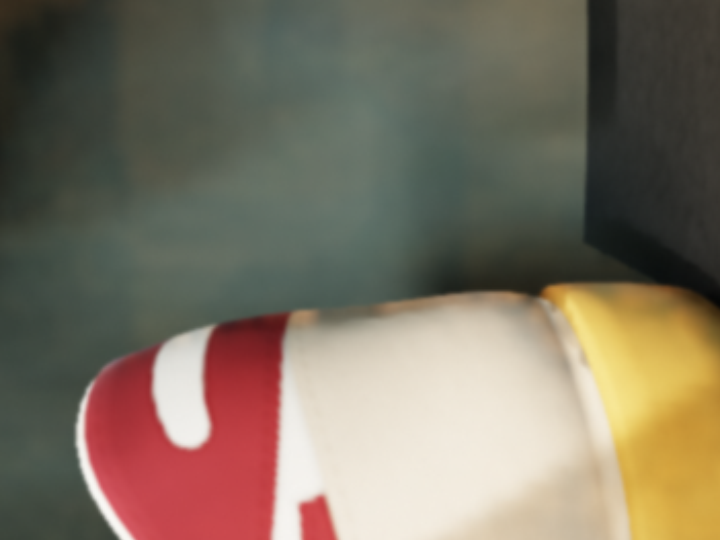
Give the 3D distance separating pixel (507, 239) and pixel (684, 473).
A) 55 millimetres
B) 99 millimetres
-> B) 99 millimetres
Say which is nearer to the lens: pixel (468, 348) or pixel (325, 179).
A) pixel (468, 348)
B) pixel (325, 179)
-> A) pixel (468, 348)
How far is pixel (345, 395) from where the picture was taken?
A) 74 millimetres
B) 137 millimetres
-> A) 74 millimetres
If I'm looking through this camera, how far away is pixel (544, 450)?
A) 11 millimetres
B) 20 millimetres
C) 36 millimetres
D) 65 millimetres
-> D) 65 millimetres
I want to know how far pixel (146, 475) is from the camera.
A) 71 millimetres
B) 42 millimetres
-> A) 71 millimetres
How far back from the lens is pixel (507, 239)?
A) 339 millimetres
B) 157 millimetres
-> B) 157 millimetres
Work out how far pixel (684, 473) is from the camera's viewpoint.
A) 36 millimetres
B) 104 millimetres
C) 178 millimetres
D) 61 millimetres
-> D) 61 millimetres
